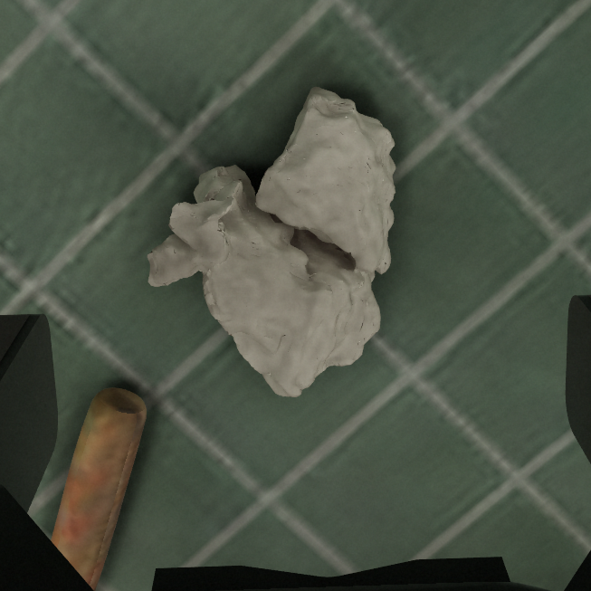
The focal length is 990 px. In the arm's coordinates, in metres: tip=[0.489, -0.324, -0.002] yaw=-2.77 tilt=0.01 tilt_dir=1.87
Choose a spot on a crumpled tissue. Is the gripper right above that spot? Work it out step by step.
Crumpled tissue: pixel (304, 316)
Going straight down, the gripper lands at: (301, 241)
Offset right in the picture ~ 0.000 m
Offset up in the picture ~ -0.012 m
Picture right, in the arm's axes = (cos(yaw), sin(yaw)) = (cos(-2.77), sin(-2.77)) = (-0.932, -0.363)
Picture up, in the arm's axes = (-sin(yaw), cos(yaw)) = (0.363, -0.932)
Move = offset right * picture right + offset up * picture up = 0.000 * (-0.932, -0.363) + (-0.012) * (0.363, -0.932) = (-0.004, 0.011) m
Goal = tip + move = (0.489, -0.324) + (-0.004, 0.011) = (0.485, -0.313) m
Length of the move = sqrt((-0.004)**2 + 0.011**2) = 0.012 m
Lined up (within 0.02 m)? 0.012 < 0.02, so yes
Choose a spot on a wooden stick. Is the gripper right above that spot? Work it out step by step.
Wooden stick: pixel (87, 541)
Going straight down, the gripper lands at: (301, 241)
Offset right in the picture ~ -0.052 m
Offset up in the picture ~ -0.074 m
Picture right, in the arm's axes = (cos(yaw), sin(yaw)) = (cos(-2.77), sin(-2.77)) = (-0.932, -0.363)
Picture up, in the arm's axes = (-sin(yaw), cos(yaw)) = (0.363, -0.932)
Move = offset right * picture right + offset up * picture up = -0.052 * (-0.932, -0.363) + (-0.074) * (0.363, -0.932) = (0.022, 0.088) m
Goal = tip + move = (0.489, -0.324) + (0.022, 0.088) = (0.511, -0.236) m
Length of the move = sqrt(0.022**2 + 0.088**2) = 0.091 m
Lined up (within 0.02 m)? 0.091 >= 0.02, so no
